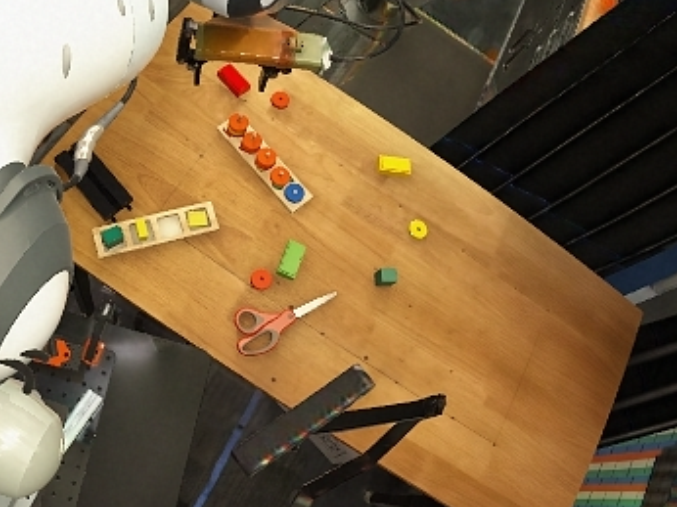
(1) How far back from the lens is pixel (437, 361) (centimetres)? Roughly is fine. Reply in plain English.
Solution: From where the picture was taken, pixel (437, 361) is about 118 centimetres away.
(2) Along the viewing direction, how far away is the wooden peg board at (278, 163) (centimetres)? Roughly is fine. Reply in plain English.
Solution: The distance between the lens and the wooden peg board at (278, 163) is 119 centimetres.
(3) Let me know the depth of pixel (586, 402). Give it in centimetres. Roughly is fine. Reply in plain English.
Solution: The image puts pixel (586, 402) at a depth of 125 centimetres.
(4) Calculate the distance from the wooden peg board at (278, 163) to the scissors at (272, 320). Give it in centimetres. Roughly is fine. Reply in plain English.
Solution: In the real scene, the wooden peg board at (278, 163) and the scissors at (272, 320) are separated by 29 centimetres, point to point.
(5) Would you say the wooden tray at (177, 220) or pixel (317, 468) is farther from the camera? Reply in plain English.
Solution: In terms of distance to the camera, between the wooden tray at (177, 220) and pixel (317, 468) the larger belongs to pixel (317, 468).
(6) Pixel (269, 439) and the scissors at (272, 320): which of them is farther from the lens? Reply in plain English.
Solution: Of pixel (269, 439) and the scissors at (272, 320), the one with the larger depth is the scissors at (272, 320).
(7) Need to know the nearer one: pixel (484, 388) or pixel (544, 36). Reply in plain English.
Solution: Weighing pixel (484, 388) against pixel (544, 36) for camera distance, the nearer is pixel (484, 388).
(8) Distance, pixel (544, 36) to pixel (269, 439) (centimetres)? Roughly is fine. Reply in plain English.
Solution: Pixel (269, 439) lies at a distance from pixel (544, 36) of about 174 centimetres.
